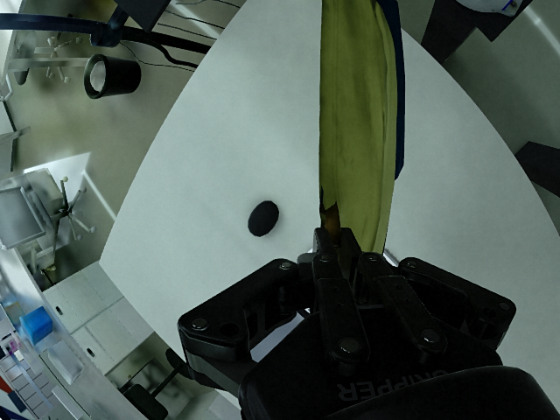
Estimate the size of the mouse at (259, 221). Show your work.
Physical size ≈ 8.6 cm
Edge pixels: (249, 232), (276, 205)
Size in the image = √((276 − 249)² + (232 − 205)²) = 38 px
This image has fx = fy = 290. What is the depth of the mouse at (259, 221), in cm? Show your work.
Depth = focal length × physical size ÷ size in the image = 290 × 8.6 ÷ 38 = 65.6 cm
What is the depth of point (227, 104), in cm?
58.0
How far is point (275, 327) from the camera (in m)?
0.117
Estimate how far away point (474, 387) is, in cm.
3.3
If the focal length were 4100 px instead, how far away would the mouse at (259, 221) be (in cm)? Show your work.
Depth = focal length × physical size ÷ size in the image = 4100 × 8.6 ÷ 38 = 927.9 cm
